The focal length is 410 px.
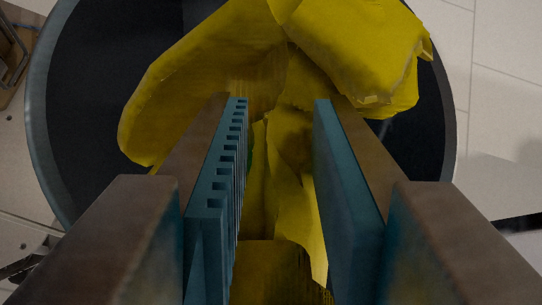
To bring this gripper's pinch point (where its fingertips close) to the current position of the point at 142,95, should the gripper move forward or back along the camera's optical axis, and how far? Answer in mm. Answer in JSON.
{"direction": "forward", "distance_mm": 29}

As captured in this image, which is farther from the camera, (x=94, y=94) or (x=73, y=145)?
(x=94, y=94)

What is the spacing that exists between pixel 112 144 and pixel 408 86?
1.133 ft

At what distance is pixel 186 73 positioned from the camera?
0.361 ft

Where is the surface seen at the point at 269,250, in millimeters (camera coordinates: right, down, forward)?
(0, 17, 71)

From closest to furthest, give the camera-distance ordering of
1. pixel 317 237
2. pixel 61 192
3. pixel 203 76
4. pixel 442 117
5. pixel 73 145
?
pixel 317 237 → pixel 203 76 → pixel 61 192 → pixel 73 145 → pixel 442 117

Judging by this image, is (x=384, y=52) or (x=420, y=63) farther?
(x=420, y=63)

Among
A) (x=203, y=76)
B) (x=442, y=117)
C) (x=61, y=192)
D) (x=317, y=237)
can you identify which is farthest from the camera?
(x=442, y=117)

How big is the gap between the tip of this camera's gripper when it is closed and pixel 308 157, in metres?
0.009

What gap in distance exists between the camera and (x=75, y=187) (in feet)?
0.85

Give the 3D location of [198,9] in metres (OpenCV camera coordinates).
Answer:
(-0.068, -0.134, 0.383)

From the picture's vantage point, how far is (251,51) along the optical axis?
10.1 cm

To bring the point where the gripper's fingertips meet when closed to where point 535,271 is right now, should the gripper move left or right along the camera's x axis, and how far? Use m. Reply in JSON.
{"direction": "right", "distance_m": 0.016}

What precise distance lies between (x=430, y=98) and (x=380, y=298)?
0.31m

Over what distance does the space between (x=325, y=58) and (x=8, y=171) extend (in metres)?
0.91

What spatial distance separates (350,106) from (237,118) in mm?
23

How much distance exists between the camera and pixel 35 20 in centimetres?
92.2

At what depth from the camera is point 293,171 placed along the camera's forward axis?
8.7 centimetres

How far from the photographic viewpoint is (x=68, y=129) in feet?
0.92

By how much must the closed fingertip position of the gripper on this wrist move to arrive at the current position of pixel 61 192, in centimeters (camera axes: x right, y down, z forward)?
(-12.2, 2.7, 14.5)

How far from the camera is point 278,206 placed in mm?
76

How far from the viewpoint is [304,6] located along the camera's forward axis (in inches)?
3.29

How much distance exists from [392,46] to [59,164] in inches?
8.74

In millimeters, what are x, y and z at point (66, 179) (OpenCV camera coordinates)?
(-123, 16, 247)

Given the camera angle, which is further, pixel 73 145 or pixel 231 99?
pixel 73 145

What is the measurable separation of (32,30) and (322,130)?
40.91 inches

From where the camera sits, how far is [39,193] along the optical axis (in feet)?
2.70
